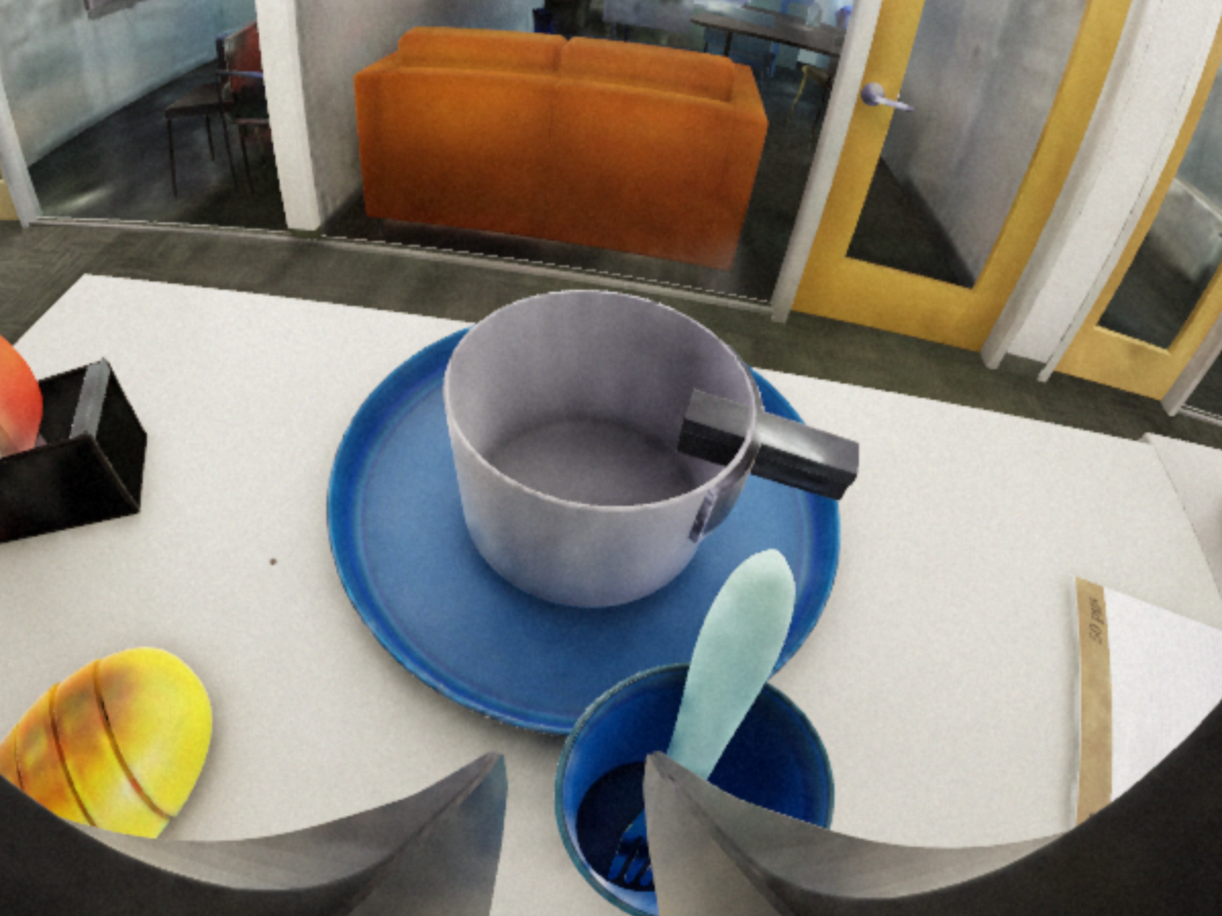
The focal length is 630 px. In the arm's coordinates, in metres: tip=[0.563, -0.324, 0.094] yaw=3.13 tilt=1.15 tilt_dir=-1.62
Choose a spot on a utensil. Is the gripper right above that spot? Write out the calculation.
Utensil: at (757, 606)
Where the gripper would land: (562, 800)
Gap right in the picture ~ 0.045 m
Gap up in the picture ~ 0.042 m
Picture right, in the arm's axes = (cos(yaw), sin(yaw)) = (cos(3.13), sin(3.13)) = (-1.000, 0.012)
Picture up, in the arm's axes = (-sin(yaw), cos(yaw)) = (-0.012, -1.000)
Move = gap right * picture right + gap up * picture up = 0.045 * (-1.000, 0.012) + 0.042 * (-0.012, -1.000) = (-0.046, -0.041) m
New position = tip + move = (0.563, -0.324) + (-0.046, -0.041) = (0.517, -0.365) m
Length of the move = sqrt((-0.046)**2 + (-0.041)**2) = 0.062 m
Lined up (within 0.02 m)? 0.062 >= 0.02, so no
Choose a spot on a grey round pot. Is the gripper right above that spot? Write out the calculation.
Grey round pot: at (596, 439)
Where the gripper would land: (562, 800)
Gap right in the picture ~ 0.019 m
Gap up in the picture ~ 0.190 m
Picture right, in the arm's axes = (cos(yaw), sin(yaw)) = (cos(3.13), sin(3.13)) = (-1.000, 0.012)
Picture up, in the arm's axes = (-sin(yaw), cos(yaw)) = (-0.012, -1.000)
Move = gap right * picture right + gap up * picture up = 0.019 * (-1.000, 0.012) + 0.190 * (-0.012, -1.000) = (-0.021, -0.190) m
New position = tip + move = (0.563, -0.324) + (-0.021, -0.190) = (0.542, -0.514) m
Length of the move = sqrt((-0.021)**2 + (-0.190)**2) = 0.191 m
Lined up (within 0.02 m)? 0.191 >= 0.02, so no
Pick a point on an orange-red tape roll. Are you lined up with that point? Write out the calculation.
Orange-red tape roll: at (54, 445)
Where the gripper would land: (562, 800)
Gap right in the picture ~ -0.237 m
Gap up in the picture ~ 0.114 m
Picture right, in the arm's axes = (cos(yaw), sin(yaw)) = (cos(3.13), sin(3.13)) = (-1.000, 0.012)
Picture up, in the arm's axes = (-sin(yaw), cos(yaw)) = (-0.012, -1.000)
Move = gap right * picture right + gap up * picture up = -0.237 * (-1.000, 0.012) + 0.114 * (-0.012, -1.000) = (0.236, -0.117) m
New position = tip + move = (0.563, -0.324) + (0.236, -0.117) = (0.799, -0.441) m
Length of the move = sqrt(0.236**2 + (-0.117)**2) = 0.263 m
Lined up (within 0.02 m)? 0.263 >= 0.02, so no
